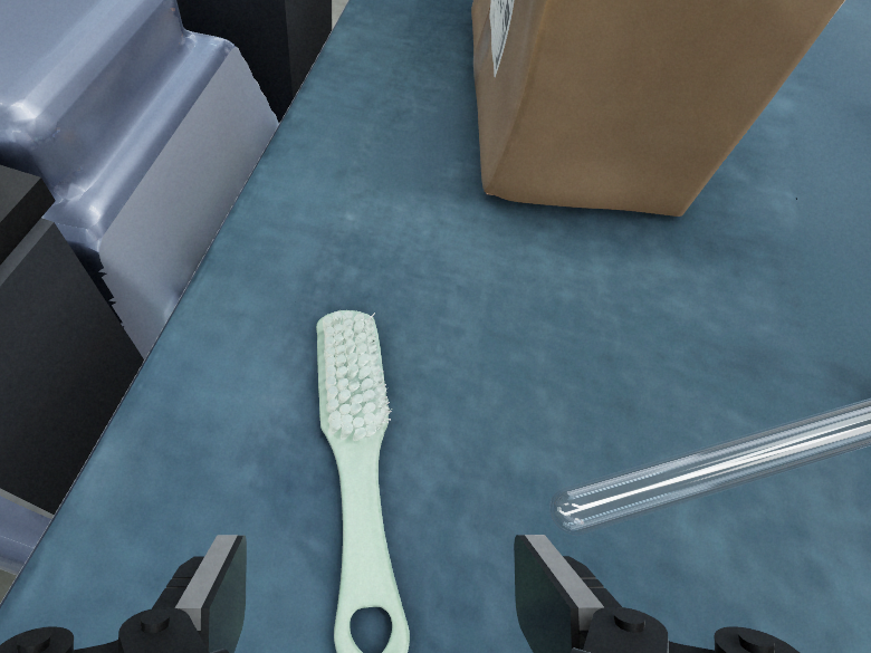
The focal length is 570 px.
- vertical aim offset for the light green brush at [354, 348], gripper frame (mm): 42 up
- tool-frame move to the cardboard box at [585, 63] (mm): 110 to the right, then 186 up, then 126 forward
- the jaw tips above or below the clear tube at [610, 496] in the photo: below
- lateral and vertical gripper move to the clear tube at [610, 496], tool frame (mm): 107 to the right, then 18 down
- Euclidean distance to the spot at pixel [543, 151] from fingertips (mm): 259
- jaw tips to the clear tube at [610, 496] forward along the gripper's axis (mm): 112
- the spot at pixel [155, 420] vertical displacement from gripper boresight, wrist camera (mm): 7 up
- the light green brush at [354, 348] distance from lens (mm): 308
